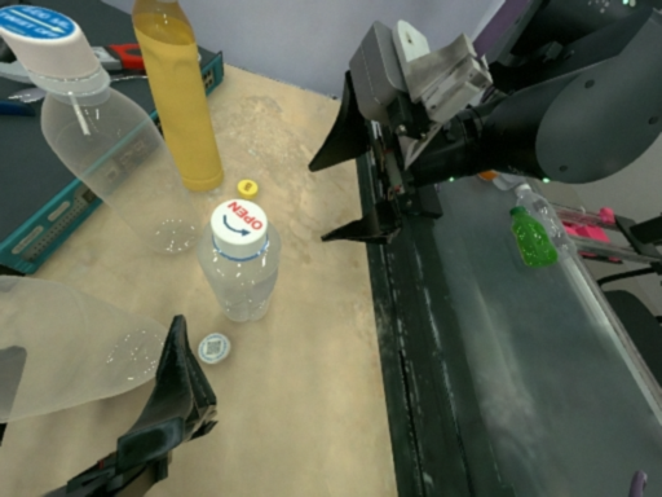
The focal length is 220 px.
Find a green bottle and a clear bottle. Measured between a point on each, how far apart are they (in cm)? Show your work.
Green bottle: at (524, 233), depth ≈ 47.8 cm
Clear bottle: at (135, 192), depth ≈ 17.1 cm
Gap in the image plane ≈ 57.7 cm
Depth gap = 47.8 - 17.1 = 30.7 cm
Total distance = √(gap in the image plane² + depth gap²) = √(57.7² + 30.7²) = 65.4 cm
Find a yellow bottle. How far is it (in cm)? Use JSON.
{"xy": [180, 52], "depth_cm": 19.0}
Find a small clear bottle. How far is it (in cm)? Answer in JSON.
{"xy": [224, 277], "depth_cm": 13.6}
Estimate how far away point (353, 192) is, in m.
0.42
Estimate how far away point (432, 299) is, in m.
0.36
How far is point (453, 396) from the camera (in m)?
0.30
